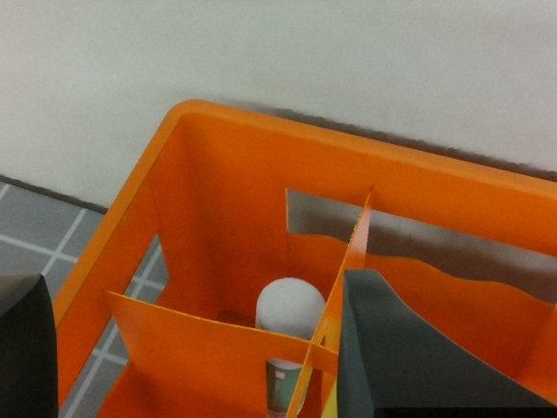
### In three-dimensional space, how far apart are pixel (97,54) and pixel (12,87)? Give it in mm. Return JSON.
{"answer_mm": 64}

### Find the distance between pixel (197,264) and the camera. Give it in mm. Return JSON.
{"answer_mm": 278}

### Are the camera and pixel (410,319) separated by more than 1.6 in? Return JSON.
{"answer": true}

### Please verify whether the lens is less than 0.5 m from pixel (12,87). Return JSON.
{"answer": true}

